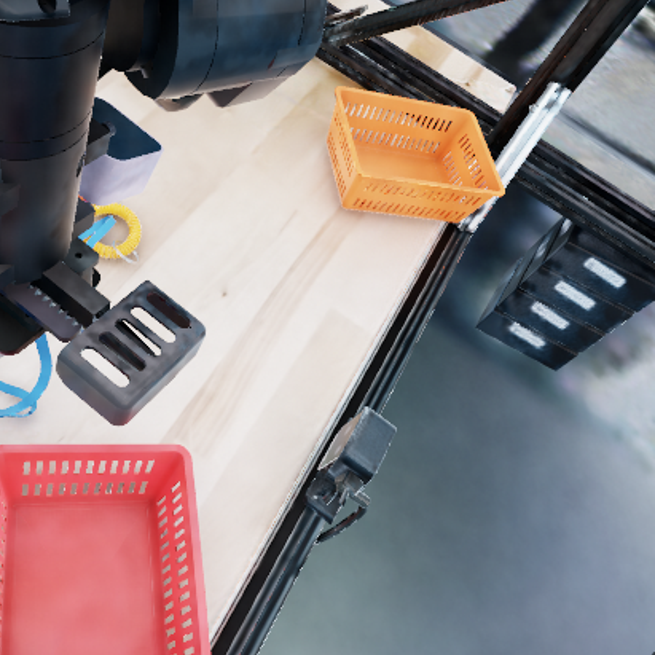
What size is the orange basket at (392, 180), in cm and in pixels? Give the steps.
True span: about 16.1 cm
Edges: (326, 144), (498, 173)
Span in pixels = sqrt((498 - 326)^2 + (173 - 144)^2) = 174 px
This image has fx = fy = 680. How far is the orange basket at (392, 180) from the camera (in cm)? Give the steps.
Depth = focal length * true span / span in pixels = 680 * 16.1 / 174 = 62.9 cm
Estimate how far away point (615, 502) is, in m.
1.62
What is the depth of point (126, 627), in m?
0.39
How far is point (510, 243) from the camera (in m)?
2.01
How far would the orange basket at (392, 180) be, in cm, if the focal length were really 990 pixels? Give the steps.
Depth = focal length * true span / span in pixels = 990 * 16.1 / 174 = 91.6 cm
